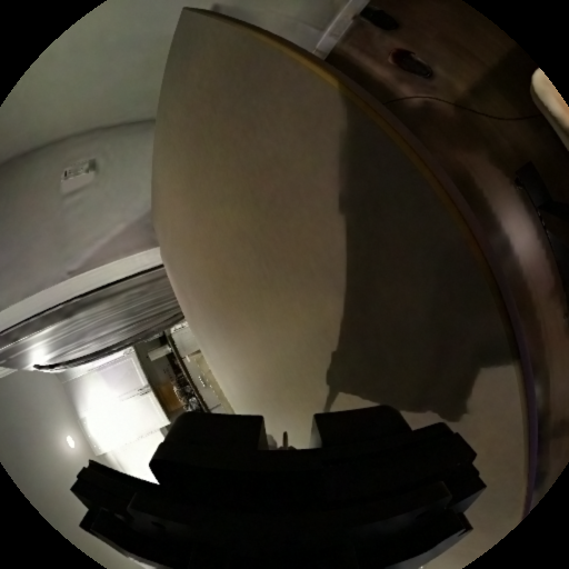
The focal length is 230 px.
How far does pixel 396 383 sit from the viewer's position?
0.115 m

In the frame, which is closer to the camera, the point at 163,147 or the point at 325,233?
the point at 325,233

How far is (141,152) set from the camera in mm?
679

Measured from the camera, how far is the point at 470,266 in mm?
69

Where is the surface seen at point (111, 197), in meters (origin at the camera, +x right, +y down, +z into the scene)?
(-0.564, -0.285, 0.569)

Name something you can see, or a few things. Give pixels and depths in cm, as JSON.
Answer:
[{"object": "slipper", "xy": [402, 58], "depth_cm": 50.7}]

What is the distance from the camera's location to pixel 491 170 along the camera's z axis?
0.528 meters

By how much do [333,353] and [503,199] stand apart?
92.9 centimetres

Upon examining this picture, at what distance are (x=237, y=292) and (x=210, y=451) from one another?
8.56 inches

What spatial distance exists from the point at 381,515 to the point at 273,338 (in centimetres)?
19.8

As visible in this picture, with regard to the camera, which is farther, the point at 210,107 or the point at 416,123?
the point at 416,123

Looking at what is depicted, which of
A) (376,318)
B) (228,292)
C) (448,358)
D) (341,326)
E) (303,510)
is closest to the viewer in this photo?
(303,510)

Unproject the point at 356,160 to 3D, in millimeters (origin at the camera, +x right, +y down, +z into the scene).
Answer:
(33, -57, 92)

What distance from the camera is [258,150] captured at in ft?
0.463

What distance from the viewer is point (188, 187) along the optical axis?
268 mm

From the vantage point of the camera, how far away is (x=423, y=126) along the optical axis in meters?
0.661

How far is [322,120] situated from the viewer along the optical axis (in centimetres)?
9.6

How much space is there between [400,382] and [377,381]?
17 mm
